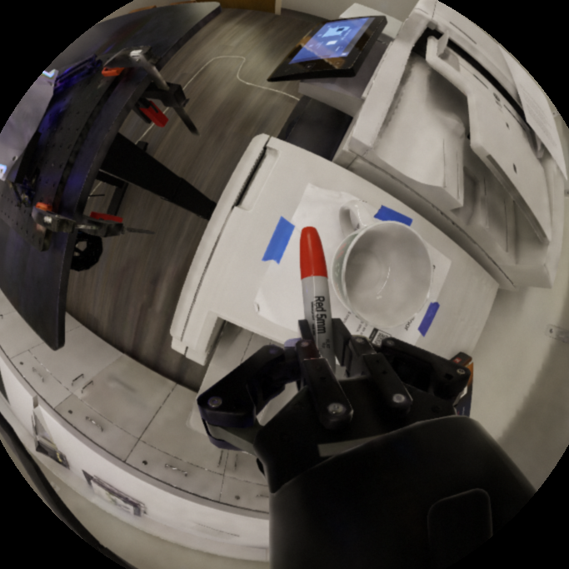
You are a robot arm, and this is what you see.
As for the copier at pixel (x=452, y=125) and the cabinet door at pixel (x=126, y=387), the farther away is the cabinet door.
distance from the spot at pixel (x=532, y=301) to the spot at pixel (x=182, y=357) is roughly 174.4 centimeters
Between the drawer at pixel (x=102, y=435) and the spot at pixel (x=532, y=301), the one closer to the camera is the spot at pixel (x=532, y=301).
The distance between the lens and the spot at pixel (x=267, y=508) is 65.9 centimeters.
